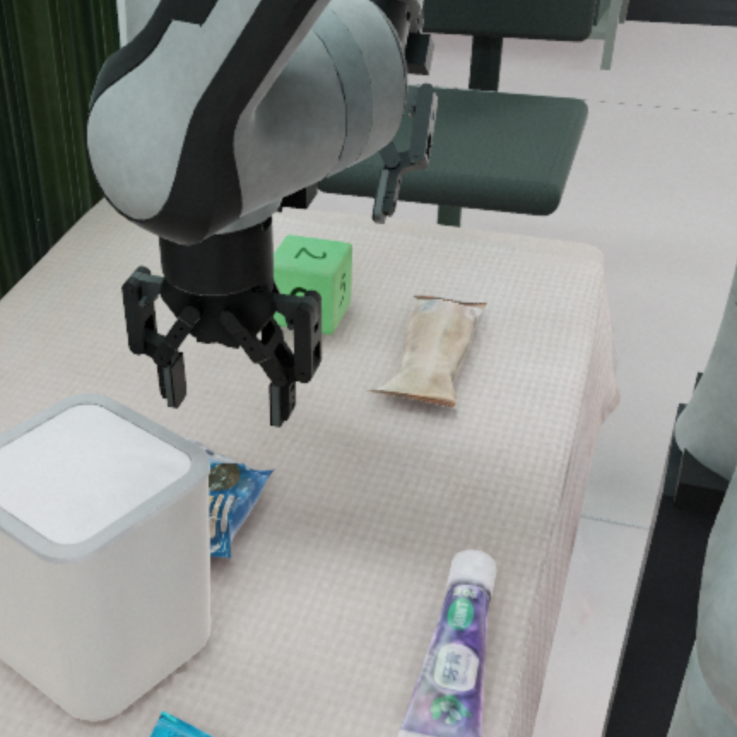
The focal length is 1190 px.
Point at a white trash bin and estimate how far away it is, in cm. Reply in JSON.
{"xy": [45, 501], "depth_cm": 76.5}
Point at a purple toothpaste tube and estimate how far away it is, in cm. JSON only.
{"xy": [455, 686], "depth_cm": 81.9}
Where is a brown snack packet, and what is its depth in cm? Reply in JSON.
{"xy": [438, 341], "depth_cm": 113.6}
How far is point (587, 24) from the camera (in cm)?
225.9
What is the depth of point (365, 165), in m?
2.126
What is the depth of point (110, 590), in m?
0.756
